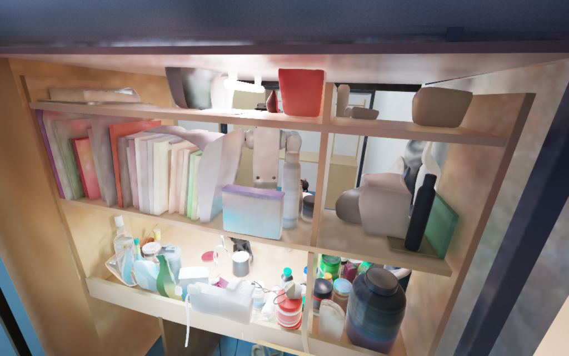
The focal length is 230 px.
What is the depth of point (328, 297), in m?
0.972
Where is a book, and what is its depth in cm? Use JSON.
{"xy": [123, 142], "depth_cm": 78.6}
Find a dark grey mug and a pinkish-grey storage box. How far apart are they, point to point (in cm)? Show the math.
Dark grey mug: pixel (238, 271), depth ≈ 118.8 cm
Pinkish-grey storage box: pixel (390, 188), depth ≈ 73.4 cm
Gap in the image plane ≈ 73.3 cm
Depth gap = 118.8 − 73.4 = 45.4 cm
Straight-line distance = √(gap in the image plane² + depth gap²) = √(73.3² + 45.4²) = 86.2 cm
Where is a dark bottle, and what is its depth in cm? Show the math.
Position in the image: (423, 196)
Edge pixels: (409, 250), (432, 174)
Apparent size = √((432 − 409)² + (250 − 174)²) = 79 px
True size ≈ 23.4 cm
Distance from the camera = focal length × true size / apparent size = 230 × 23.4 / 79 = 68.1 cm
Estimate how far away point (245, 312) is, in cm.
67.0
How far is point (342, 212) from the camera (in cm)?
82.0
